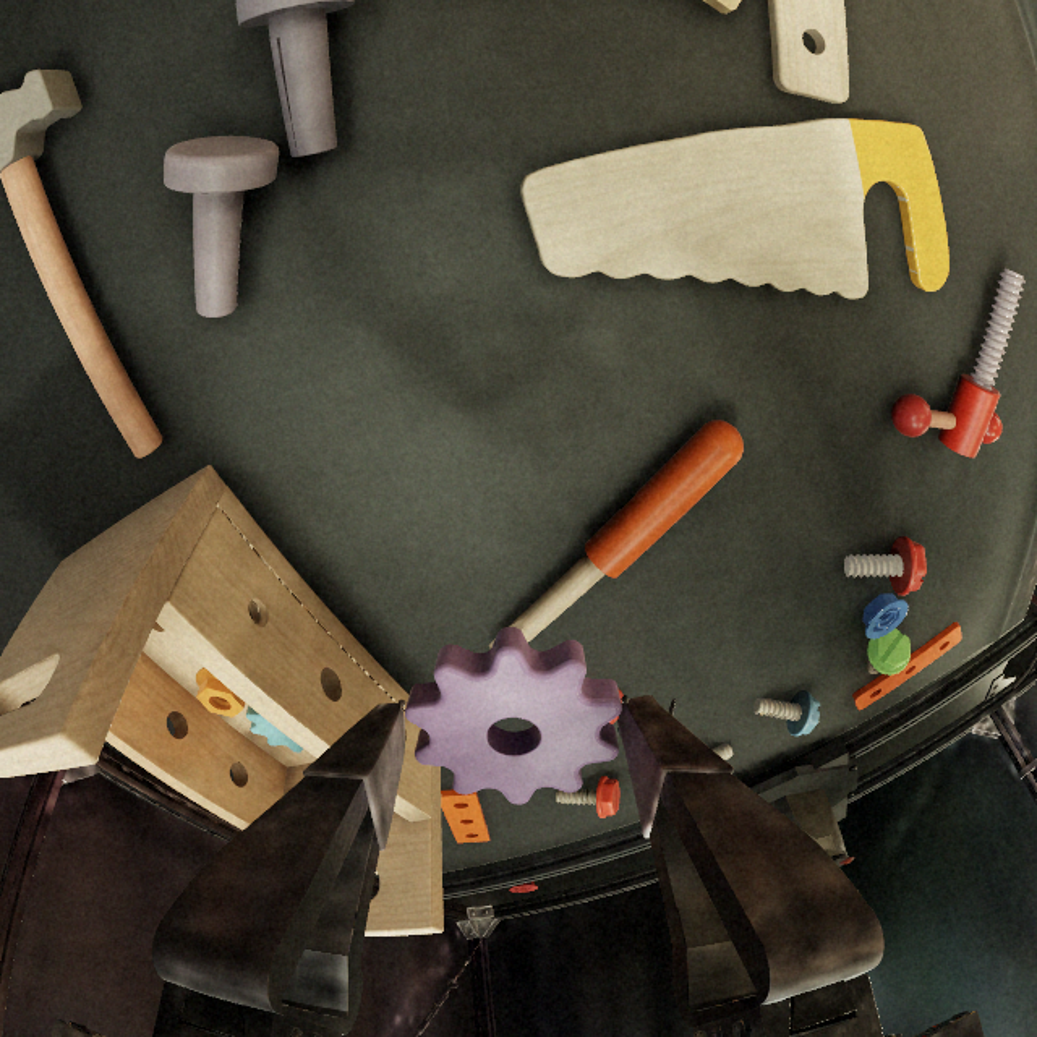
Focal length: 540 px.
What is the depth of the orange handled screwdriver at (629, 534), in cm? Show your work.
Actual size ≈ 2.0 cm
Opposite edges: (611, 516), (645, 550)
Size in the image = sqrt((645 - 611)^2 + (550 - 516)^2) = 48 px
Distance = focal length * actual size / size in the image = 540 * 2.0 / 48 = 22.5 cm
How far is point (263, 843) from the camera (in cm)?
7.3
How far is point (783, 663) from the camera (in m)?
0.32
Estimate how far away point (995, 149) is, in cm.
12.9
